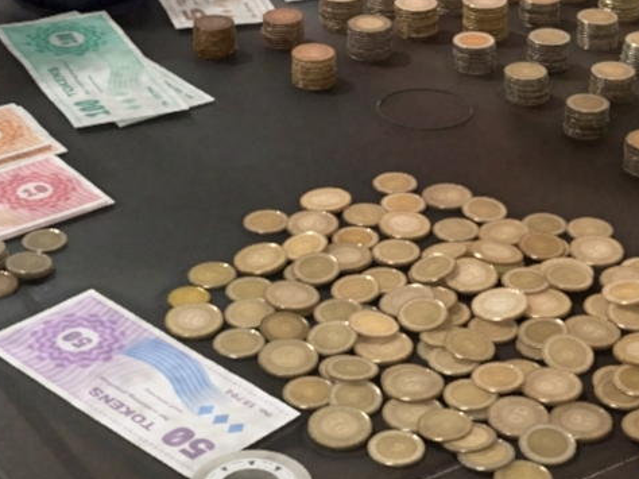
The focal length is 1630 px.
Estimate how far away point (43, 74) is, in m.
1.01
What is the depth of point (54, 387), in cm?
72.9
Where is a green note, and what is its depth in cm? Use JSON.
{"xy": [78, 53], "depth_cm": 103.9}
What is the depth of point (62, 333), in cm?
76.5
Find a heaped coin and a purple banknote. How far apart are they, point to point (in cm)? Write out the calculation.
Heaped coin: at (507, 374), depth ≈ 73.1 cm
Purple banknote: at (96, 366), depth ≈ 74.4 cm
Gap in the image plane ≈ 18.6 cm
Depth gap = 74.4 − 73.1 = 1.3 cm
Straight-line distance = √(gap in the image plane² + depth gap²) = √(18.6² + 1.3²) = 18.6 cm
